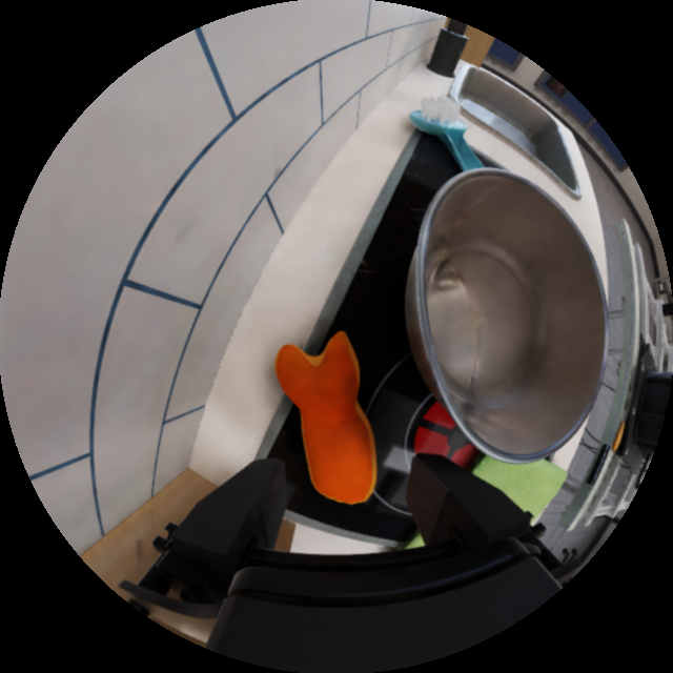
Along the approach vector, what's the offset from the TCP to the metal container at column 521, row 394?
2.0 cm
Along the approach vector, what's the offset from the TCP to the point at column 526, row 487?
1.4 cm
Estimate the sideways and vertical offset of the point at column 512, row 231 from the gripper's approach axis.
right by 9.1 cm, then up by 11.2 cm
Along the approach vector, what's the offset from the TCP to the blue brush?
1.2 cm
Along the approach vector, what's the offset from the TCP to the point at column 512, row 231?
1.7 cm
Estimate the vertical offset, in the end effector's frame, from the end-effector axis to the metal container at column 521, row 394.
up by 2.3 cm
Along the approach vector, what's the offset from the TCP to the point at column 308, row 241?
3.6 cm
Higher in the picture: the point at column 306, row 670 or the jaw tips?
the jaw tips
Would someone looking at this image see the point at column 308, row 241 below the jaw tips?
no
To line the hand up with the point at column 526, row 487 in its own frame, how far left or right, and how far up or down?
right by 11.7 cm, then down by 4.1 cm
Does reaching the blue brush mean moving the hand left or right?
right
